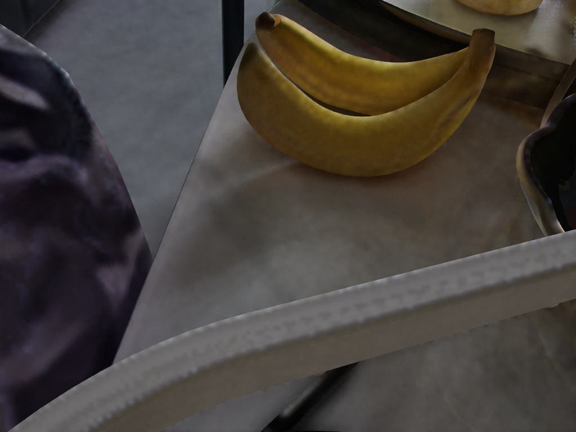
(1) If you measured straight from the bananas at (296, 122) to point (311, 261) with a ruler, what would you get?
a: 0.198 m
b: 0.118 m
c: 0.042 m
d: 0.070 m
Solution: d
(2) If you measured straight from point (330, 95) to point (3, 174) with a ruler, what would you get?
a: 0.052 m
b: 0.193 m
c: 0.080 m
d: 0.124 m
Solution: b
(3) If you measured straight from point (566, 113) to point (444, 243) with a ruler, what would you get?
a: 0.058 m
b: 0.083 m
Solution: b
(4) If you measured straight from point (21, 245) to point (520, 114) with a ruler, what would you get?
a: 0.168 m
b: 0.093 m
c: 0.303 m
d: 0.052 m
Solution: c
